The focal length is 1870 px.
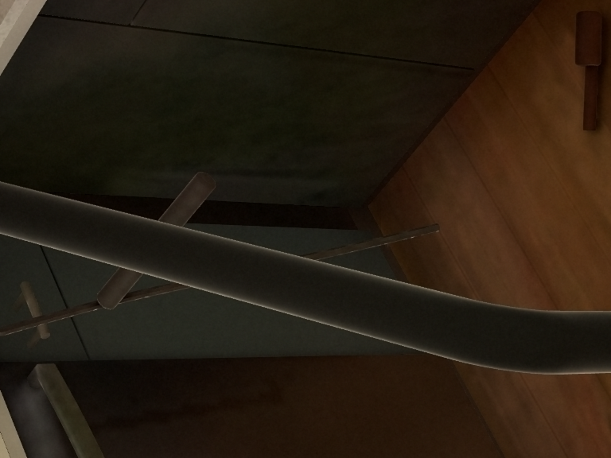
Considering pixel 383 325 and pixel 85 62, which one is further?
pixel 85 62

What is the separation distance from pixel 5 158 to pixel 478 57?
691mm

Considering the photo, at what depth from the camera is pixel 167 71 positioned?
92.08 inches

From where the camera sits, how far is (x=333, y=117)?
2.578 metres

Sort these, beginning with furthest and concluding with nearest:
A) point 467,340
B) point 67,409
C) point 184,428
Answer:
point 184,428 > point 67,409 > point 467,340

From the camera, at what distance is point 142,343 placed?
92.38 inches

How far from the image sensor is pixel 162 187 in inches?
99.99

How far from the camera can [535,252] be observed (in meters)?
2.684

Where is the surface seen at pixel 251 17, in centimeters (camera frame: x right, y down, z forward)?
(-6.8, -26.4, 232.0)

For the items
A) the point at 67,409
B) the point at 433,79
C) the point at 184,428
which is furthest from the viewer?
the point at 433,79

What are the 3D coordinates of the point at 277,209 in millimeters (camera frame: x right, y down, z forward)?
(-41, -28, 2728)

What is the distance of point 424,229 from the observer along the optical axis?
1.637 metres

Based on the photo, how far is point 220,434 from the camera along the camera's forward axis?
2.295m

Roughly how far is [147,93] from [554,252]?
2.174ft

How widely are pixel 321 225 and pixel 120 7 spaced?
66.1 cm

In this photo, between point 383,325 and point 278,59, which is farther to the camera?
point 278,59

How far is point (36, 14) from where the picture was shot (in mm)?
2093

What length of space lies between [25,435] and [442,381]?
27.97 inches

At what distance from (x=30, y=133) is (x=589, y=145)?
796 millimetres

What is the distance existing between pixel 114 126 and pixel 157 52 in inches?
5.35

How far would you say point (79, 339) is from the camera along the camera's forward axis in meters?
2.289

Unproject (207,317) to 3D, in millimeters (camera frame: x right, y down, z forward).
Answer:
(-129, 116, 2448)

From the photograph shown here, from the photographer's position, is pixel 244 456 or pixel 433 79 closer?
pixel 244 456
